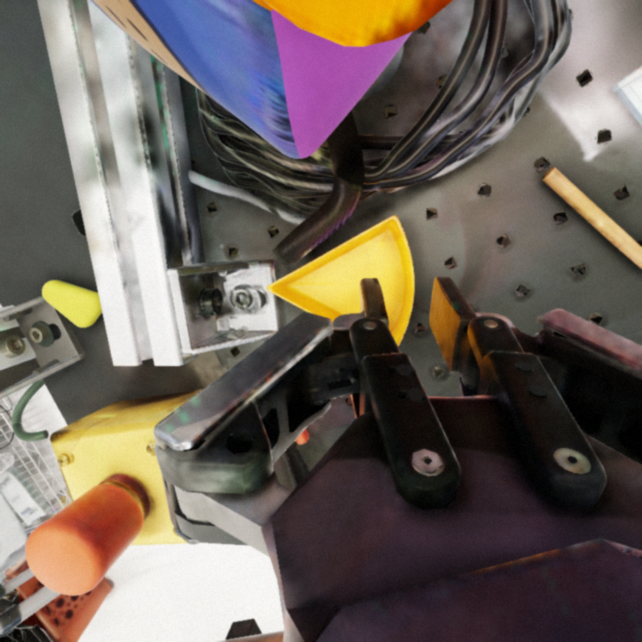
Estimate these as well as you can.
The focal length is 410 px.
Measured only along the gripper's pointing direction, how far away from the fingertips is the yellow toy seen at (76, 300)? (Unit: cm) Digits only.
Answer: 6.6
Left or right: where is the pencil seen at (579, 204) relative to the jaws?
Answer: right
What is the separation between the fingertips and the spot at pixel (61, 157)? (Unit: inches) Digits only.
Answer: 8.6
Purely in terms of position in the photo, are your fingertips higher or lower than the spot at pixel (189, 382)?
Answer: higher
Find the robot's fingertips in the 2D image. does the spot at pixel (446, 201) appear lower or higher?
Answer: higher
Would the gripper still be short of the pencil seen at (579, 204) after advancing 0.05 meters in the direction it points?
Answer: nope
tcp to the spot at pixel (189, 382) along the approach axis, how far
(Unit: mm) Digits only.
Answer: 51
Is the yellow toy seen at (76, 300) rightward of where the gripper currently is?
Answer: nope
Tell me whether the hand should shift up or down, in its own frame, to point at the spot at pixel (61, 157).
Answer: up
